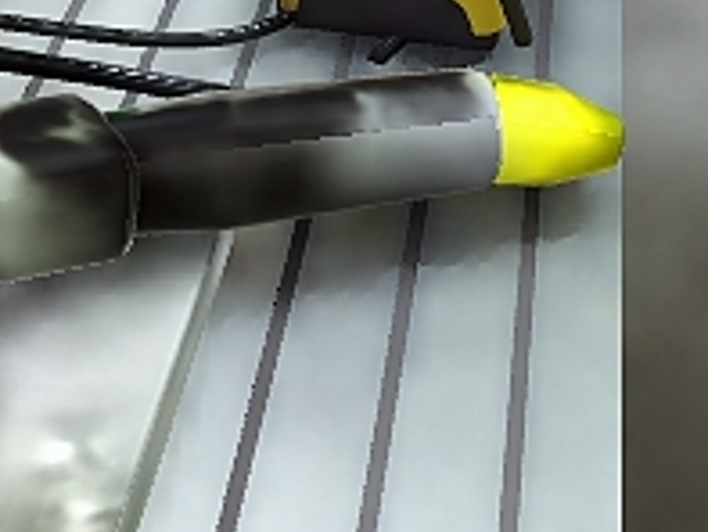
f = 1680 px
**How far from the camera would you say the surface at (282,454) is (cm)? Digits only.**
37.9

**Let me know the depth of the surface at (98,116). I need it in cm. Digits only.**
40.1

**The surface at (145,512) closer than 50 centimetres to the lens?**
Yes

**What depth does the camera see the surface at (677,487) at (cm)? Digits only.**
135.7

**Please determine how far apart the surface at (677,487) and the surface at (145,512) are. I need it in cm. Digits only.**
104.4

